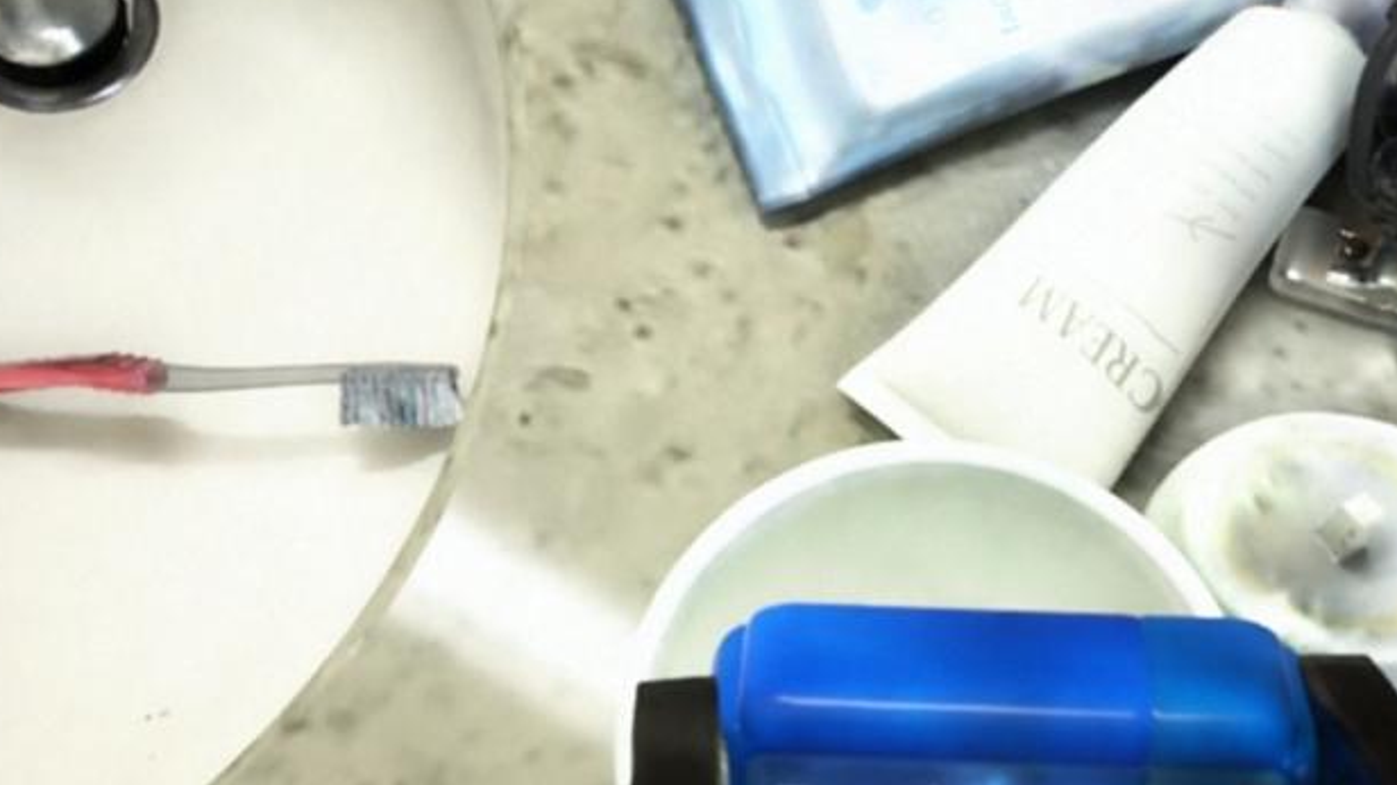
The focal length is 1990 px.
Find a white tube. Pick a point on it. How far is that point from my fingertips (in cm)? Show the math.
Where the fingertips would meet: at (998, 751), depth ≈ 17.9 cm
White tube: at (1012, 359), depth ≈ 32.6 cm
Forward = object depth - fingertip depth = 32.6 - 17.9 = 14.7 cm
Right of the fingertips ≈ 1.4 cm
Down from the fingertips ≈ -4.5 cm
Total distance = √(forward² + right² + down²) = √(14.7² + 1.4² + (-4.5)²) = 15.4 cm
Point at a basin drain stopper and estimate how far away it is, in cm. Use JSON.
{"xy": [60, 17], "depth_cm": 51.8}
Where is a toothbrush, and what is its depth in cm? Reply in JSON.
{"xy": [366, 404], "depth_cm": 43.0}
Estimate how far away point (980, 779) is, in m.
0.16
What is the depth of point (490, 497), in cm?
33.1
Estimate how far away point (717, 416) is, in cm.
33.8
